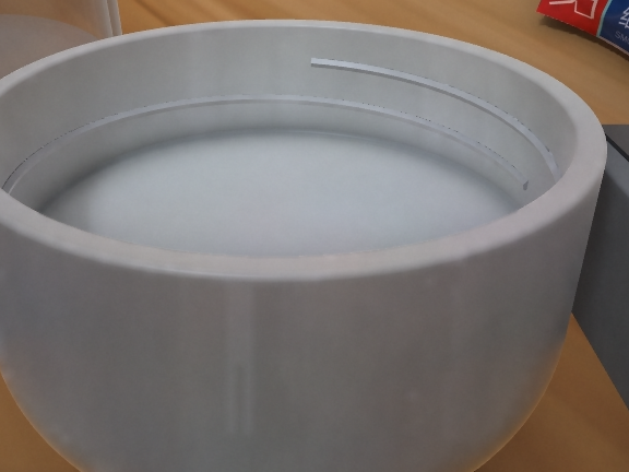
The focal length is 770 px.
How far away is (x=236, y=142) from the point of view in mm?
105

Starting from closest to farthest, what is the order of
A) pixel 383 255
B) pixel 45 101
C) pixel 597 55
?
1. pixel 383 255
2. pixel 45 101
3. pixel 597 55

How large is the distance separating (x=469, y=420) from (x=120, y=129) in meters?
0.06

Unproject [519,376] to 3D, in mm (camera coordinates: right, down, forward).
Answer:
(17, 12, 65)

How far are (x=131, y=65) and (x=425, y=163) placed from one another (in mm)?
39

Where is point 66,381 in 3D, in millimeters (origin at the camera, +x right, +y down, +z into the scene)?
(-20, 12, 60)

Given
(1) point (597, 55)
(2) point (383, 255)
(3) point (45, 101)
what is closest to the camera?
(2) point (383, 255)

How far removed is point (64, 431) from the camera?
6.4 centimetres

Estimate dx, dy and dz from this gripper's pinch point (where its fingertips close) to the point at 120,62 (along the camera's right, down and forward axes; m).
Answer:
(-0.020, -0.018, 0.005)

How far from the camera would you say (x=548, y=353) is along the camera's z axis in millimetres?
68

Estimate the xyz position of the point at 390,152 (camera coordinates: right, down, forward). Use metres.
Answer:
(0.010, -0.011, 0.103)

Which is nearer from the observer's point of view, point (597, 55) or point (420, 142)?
point (420, 142)

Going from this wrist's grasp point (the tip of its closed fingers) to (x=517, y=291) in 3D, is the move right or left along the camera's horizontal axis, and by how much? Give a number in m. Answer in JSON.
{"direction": "right", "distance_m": 0.019}

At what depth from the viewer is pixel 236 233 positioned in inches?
3.32

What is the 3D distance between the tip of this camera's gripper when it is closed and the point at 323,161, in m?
0.01

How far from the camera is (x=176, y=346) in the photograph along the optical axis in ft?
0.17

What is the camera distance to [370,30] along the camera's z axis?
99 mm

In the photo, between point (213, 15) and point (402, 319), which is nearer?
point (402, 319)

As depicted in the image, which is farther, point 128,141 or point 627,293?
point 128,141

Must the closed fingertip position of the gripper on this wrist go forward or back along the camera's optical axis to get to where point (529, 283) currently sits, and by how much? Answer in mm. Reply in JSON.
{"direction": "back", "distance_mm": 30}

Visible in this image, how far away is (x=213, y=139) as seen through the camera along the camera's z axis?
0.11 meters

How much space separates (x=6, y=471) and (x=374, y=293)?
105 mm

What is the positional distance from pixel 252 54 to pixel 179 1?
0.567ft

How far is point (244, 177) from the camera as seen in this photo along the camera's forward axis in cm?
9.6

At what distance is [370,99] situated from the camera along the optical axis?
10.3 cm
